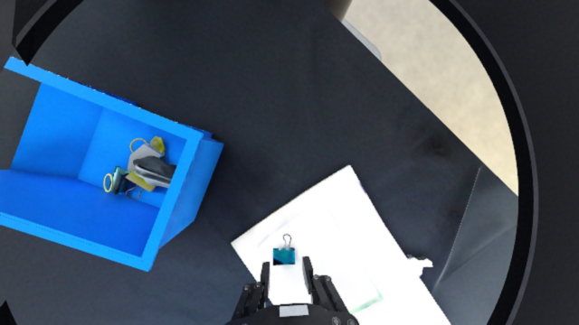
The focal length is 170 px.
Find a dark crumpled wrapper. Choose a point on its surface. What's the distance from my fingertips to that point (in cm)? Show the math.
Where the fingertips would meet: pixel (286, 266), depth ≈ 17.9 cm
Dark crumpled wrapper: pixel (159, 175), depth ≈ 18.1 cm
Ahead = object depth - fingertip depth = 18.1 - 17.9 = 0.2 cm
Right of the fingertips ≈ -13.5 cm
Down from the fingertips ≈ -9.6 cm
Distance = sqrt(ahead^2 + right^2 + down^2) = sqrt(0.2^2 + (-13.5)^2 + (-9.6)^2) = 16.6 cm
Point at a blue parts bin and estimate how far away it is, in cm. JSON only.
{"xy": [63, 206], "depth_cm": 14.5}
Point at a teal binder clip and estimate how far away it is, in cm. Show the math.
Location: (118, 179)
Edge pixels: (118, 193), (121, 168)
Apparent span = sqrt((121 - 118)^2 + (193 - 168)^2) = 25 px
Physical span ≈ 2.8 cm
Depth = focal length * physical span / apparent span = 170 * 2.8 / 25 = 19.0 cm
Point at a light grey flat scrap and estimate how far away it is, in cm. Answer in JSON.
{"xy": [141, 153], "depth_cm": 18.5}
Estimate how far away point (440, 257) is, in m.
0.228
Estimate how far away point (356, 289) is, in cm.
21.5
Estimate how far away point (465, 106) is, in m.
1.000
